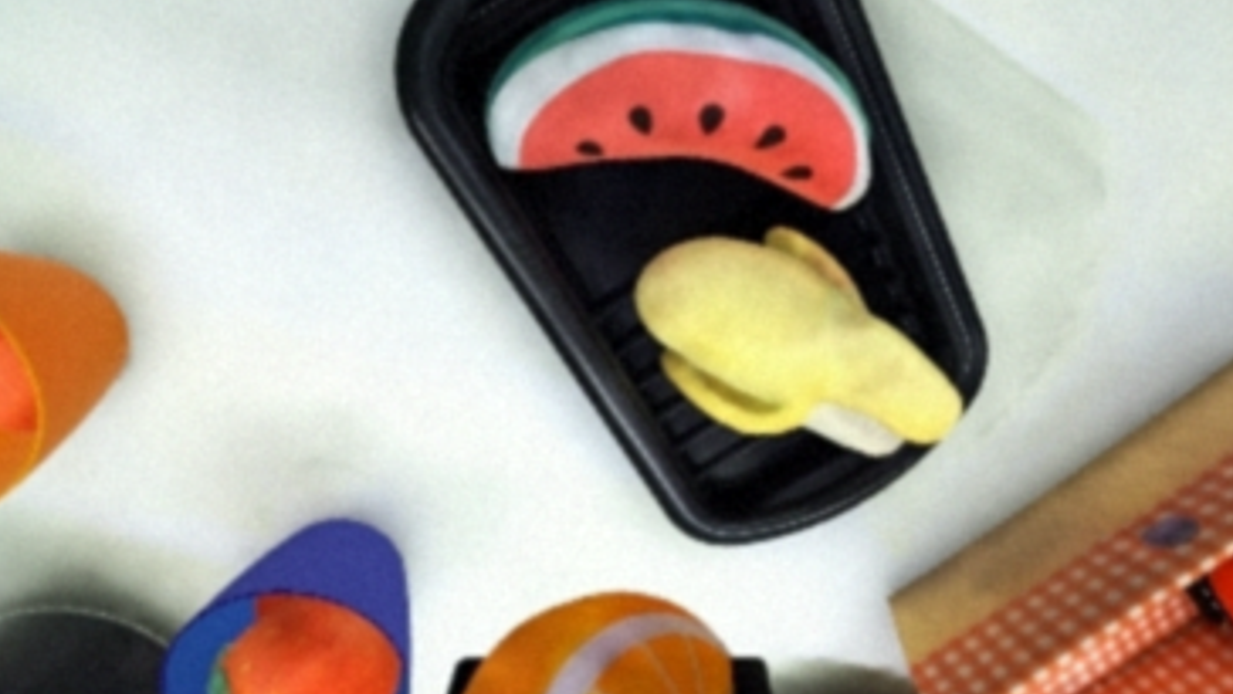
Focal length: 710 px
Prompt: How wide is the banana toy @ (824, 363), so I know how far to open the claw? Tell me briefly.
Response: 6.9 cm wide.

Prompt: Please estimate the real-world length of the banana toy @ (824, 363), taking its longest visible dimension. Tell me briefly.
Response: around 11.2 cm

